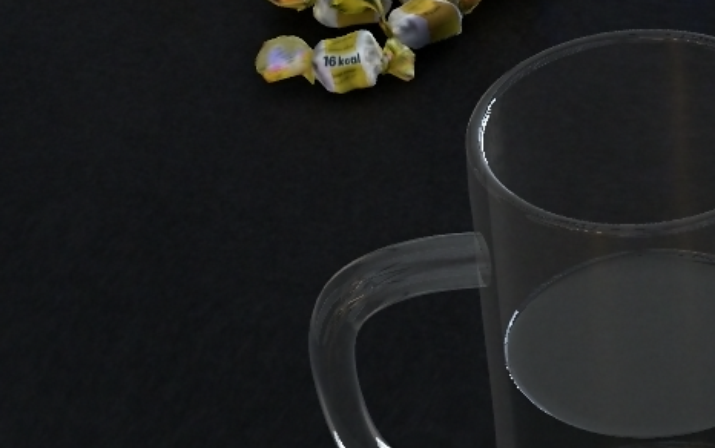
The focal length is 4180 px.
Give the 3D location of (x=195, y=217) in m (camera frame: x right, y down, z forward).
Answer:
(-0.050, -0.002, 1.290)

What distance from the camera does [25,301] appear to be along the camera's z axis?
1264 millimetres

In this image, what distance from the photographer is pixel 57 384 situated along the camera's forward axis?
1232 mm

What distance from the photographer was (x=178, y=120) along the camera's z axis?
1331mm

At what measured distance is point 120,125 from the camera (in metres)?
1.33

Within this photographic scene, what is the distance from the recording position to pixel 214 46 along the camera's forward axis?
1.36 metres

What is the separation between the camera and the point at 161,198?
129.9 centimetres

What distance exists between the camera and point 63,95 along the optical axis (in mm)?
1348

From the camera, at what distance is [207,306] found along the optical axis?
4.115ft

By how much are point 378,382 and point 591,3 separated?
0.651ft

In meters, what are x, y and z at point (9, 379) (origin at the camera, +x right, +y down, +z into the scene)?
(-0.102, 0.046, 1.235)

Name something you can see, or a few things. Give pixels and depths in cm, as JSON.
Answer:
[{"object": "clear glass mug", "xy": [703, 393], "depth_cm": 104.7}]
